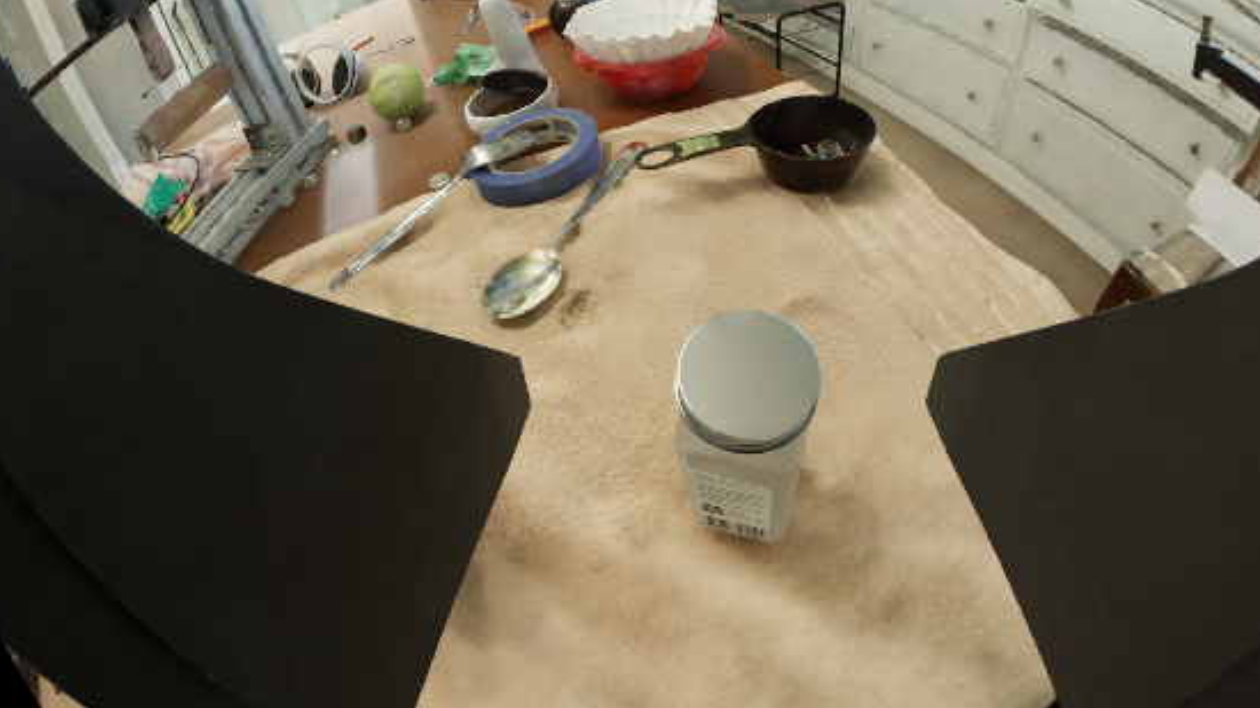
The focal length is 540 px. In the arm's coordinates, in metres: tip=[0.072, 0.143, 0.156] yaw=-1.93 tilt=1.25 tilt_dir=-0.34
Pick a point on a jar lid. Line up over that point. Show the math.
Jar lid: pixel (752, 376)
Where the gripper would land: (745, 569)
Error right in the image ≈ 0.004 m
Error up in the image ≈ 0.032 m
Image right, in the arm's axes = (cos(yaw), sin(yaw)) = (cos(-1.93), sin(-1.93)) = (-0.352, -0.936)
Image up, in the arm's axes = (-sin(yaw), cos(yaw)) = (0.936, -0.352)
Move = error right * image right + error up * image up = 0.004 * (-0.352, -0.936) + 0.032 * (0.936, -0.352) = (0.029, -0.015) m
Target = tip + move = (0.072, 0.143) + (0.029, -0.015) = (0.101, 0.128) m
Distance to move = sqrt(0.029^2 + (-0.015)^2) = 0.033 m
Lined up before the move (within 0.02 m)? 0.033 >= 0.02, so no
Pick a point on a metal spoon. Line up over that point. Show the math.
Metal spoon: pixel (509, 143)
Where the gripper would land: (745, 569)
Error right in the image ≈ -0.168 m
Error up in the image ≈ 0.297 m
Image right, in the arm's axes = (cos(yaw), sin(yaw)) = (cos(-1.93), sin(-1.93)) = (-0.352, -0.936)
Image up, in the arm's axes = (-sin(yaw), cos(yaw)) = (0.936, -0.352)
Move = error right * image right + error up * image up = -0.168 * (-0.352, -0.936) + 0.297 * (0.936, -0.352) = (0.337, 0.053) m
Target = tip + move = (0.072, 0.143) + (0.337, 0.053) = (0.409, 0.196) m
Distance to move = sqrt(0.337^2 + 0.053^2) = 0.341 m
Lined up before the move (within 0.02 m)? 0.341 >= 0.02, so no
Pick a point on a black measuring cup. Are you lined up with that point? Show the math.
Black measuring cup: pixel (786, 138)
Where the gripper would land: (745, 569)
Error right in the image ≈ 0.045 m
Error up in the image ≈ 0.303 m
Image right, in the arm's axes = (cos(yaw), sin(yaw)) = (cos(-1.93), sin(-1.93)) = (-0.352, -0.936)
Image up, in the arm's axes = (-sin(yaw), cos(yaw)) = (0.936, -0.352)
Move = error right * image right + error up * image up = 0.045 * (-0.352, -0.936) + 0.303 * (0.936, -0.352) = (0.268, -0.149) m
Target = tip + move = (0.072, 0.143) + (0.268, -0.149) = (0.340, -0.006) m
Distance to move = sqrt(0.268^2 + (-0.149)^2) = 0.307 m
Lined up (within 0.02 m)? 0.307 >= 0.02, so no
